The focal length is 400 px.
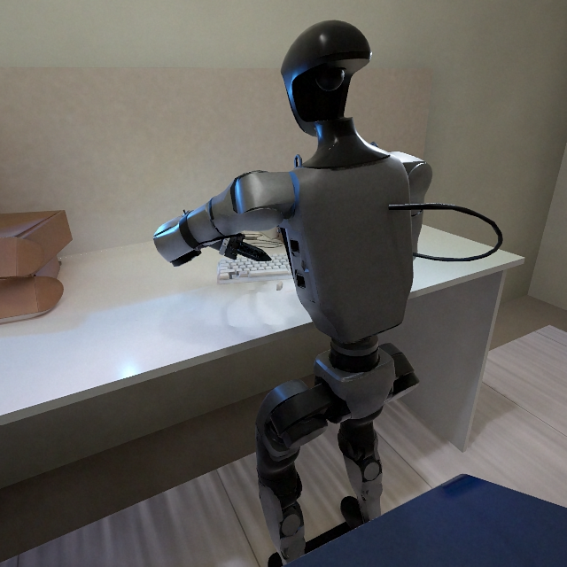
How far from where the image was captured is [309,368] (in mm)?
1894

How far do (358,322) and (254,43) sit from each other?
1035 millimetres

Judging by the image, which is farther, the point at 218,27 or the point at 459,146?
the point at 459,146

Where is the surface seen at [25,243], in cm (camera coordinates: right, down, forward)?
(-53.9, -8.4, 83.1)

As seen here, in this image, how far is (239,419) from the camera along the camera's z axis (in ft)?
5.432

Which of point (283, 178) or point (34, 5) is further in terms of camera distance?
point (34, 5)

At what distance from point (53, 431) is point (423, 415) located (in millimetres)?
1377

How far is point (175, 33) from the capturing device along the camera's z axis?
1.140 metres

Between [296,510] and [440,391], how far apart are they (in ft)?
2.491

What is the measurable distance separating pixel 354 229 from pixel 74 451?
1422 millimetres

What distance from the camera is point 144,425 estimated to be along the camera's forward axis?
1.574 meters

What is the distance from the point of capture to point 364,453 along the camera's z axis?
102.2cm

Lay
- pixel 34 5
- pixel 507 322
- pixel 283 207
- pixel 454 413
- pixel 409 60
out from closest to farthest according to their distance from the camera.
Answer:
1. pixel 283 207
2. pixel 34 5
3. pixel 454 413
4. pixel 409 60
5. pixel 507 322

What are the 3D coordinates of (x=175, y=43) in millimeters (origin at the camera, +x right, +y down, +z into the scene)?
(-311, -692, 1150)

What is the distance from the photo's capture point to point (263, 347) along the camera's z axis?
171.4 cm

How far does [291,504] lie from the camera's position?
934 mm

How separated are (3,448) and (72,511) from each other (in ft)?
1.047

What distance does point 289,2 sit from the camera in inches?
49.35

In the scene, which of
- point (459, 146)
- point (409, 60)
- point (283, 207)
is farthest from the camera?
point (459, 146)

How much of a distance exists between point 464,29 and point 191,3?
112.0 centimetres

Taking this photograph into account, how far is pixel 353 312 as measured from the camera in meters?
0.639

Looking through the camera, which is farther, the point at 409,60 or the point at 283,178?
the point at 409,60

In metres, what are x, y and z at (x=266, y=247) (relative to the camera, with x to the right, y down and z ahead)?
(-0.053, -0.110, 1.225)
